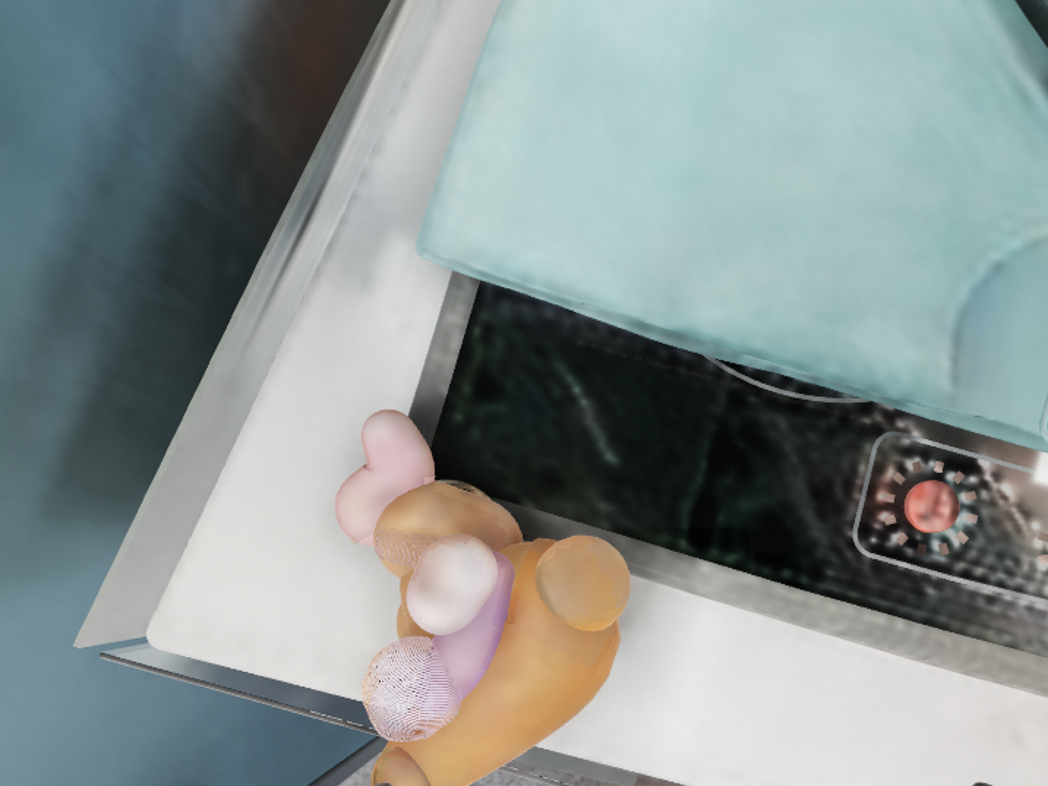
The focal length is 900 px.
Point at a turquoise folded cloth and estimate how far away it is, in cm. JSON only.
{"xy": [918, 150], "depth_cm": 19.8}
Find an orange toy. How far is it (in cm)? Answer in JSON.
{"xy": [505, 660], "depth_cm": 17.3}
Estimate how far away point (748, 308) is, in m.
0.199
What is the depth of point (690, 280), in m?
0.200
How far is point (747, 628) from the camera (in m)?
0.207
